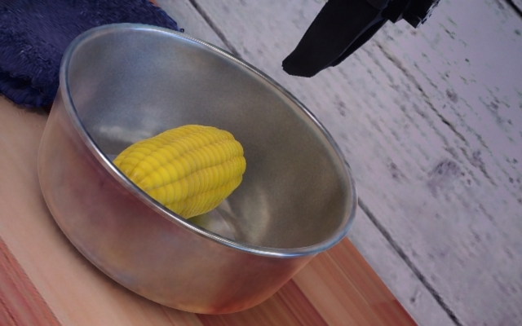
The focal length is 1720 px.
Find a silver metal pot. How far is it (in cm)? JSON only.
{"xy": [90, 127], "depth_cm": 63.6}
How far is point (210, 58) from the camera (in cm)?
64.6
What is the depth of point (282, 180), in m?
0.647
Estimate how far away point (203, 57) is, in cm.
64.5
